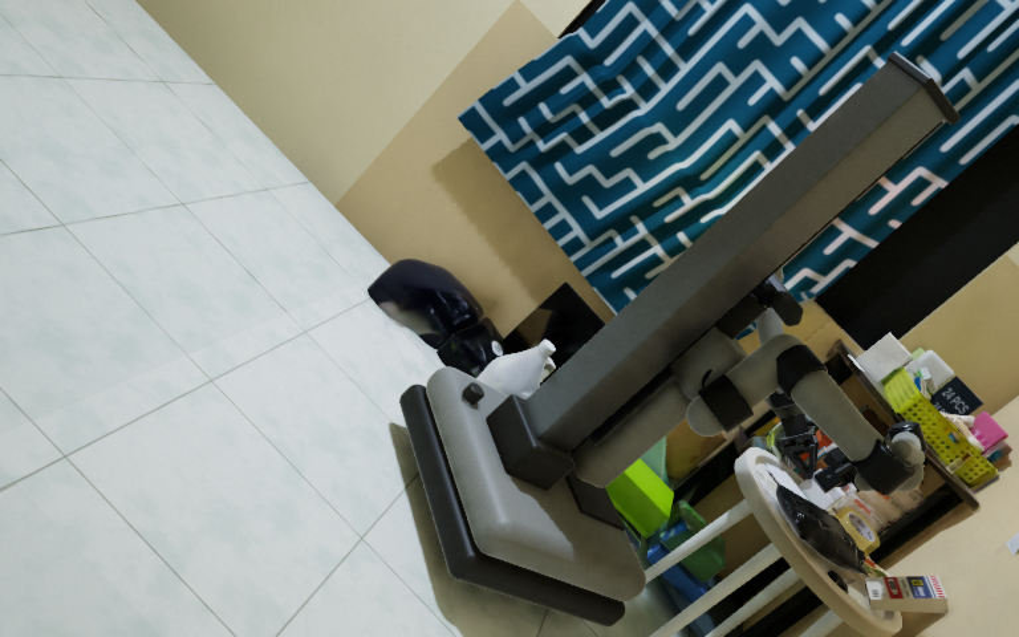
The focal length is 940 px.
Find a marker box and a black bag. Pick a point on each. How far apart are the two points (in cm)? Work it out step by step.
Marker box: at (897, 600), depth ≈ 187.6 cm
Black bag: at (814, 523), depth ≈ 186.2 cm
Offset in the image plane ≈ 23.2 cm
Depth offset = 187.6 - 186.2 = 1.4 cm
Distance = √(offset in the image plane² + depth offset²) = √(23.2² + 1.4²) = 23.2 cm
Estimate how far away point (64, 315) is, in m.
1.559
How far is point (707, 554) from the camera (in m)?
2.369
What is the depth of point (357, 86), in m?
2.640
